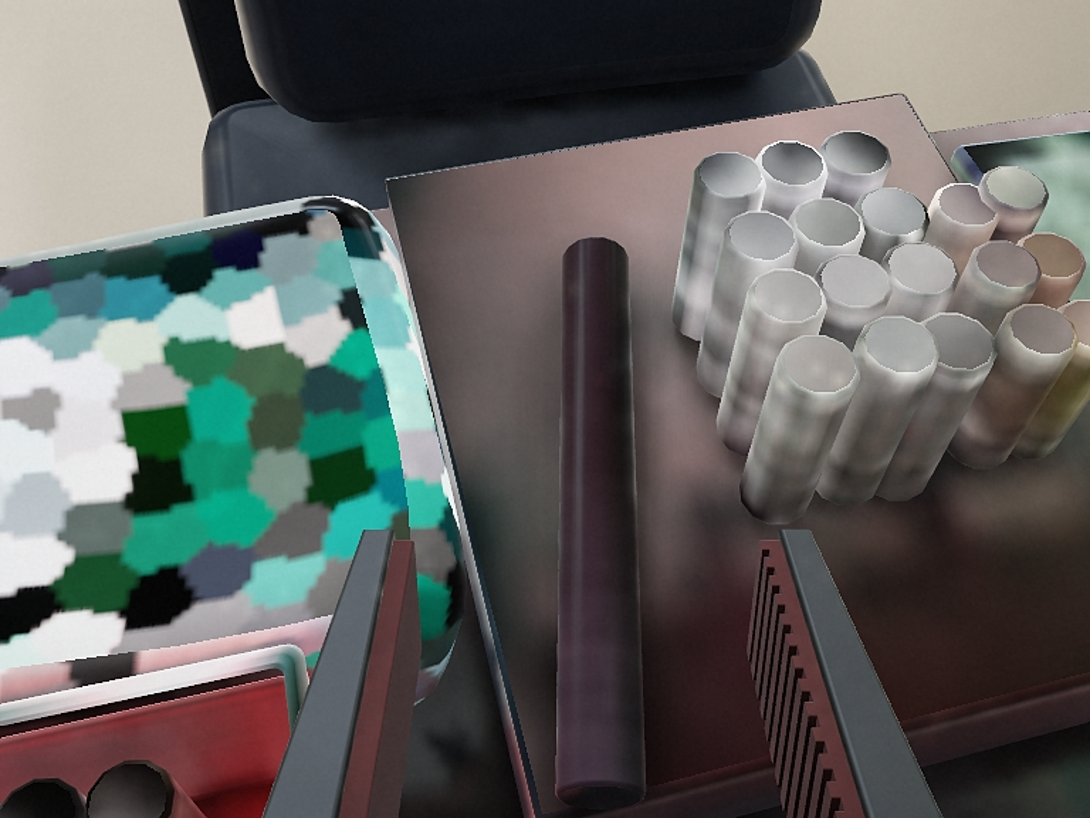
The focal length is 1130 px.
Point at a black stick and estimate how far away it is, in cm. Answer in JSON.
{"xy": [616, 733], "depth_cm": 20.4}
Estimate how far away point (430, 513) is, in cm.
22.8
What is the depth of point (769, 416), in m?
0.222
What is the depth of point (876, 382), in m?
0.215
